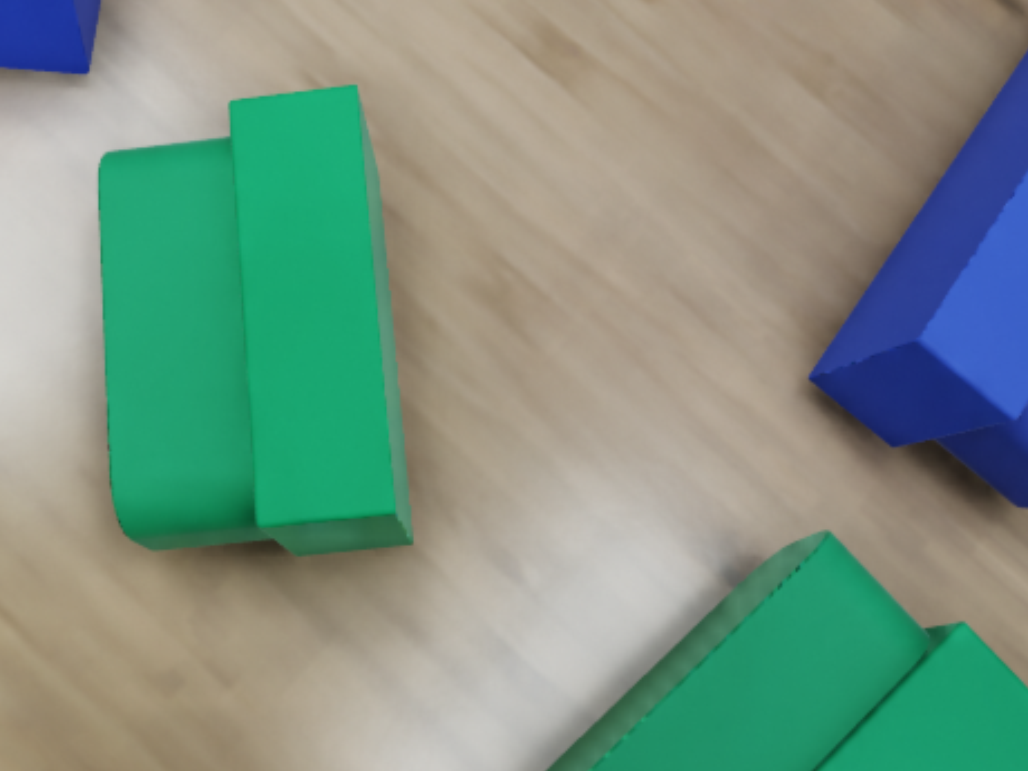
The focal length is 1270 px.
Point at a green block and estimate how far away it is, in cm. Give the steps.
Pixel: (195, 378)
Edges: (226, 136), (264, 540)
Size in the image = sqrt((264 - 226)**2 + (540 - 136)**2) = 406 px
Real size ~ 6.0 cm
Depth = focal length * real size / size in the image = 1270 * 6.0 / 406 = 18.8 cm
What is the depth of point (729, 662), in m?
0.172
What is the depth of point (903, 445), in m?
0.213
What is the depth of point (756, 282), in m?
0.217
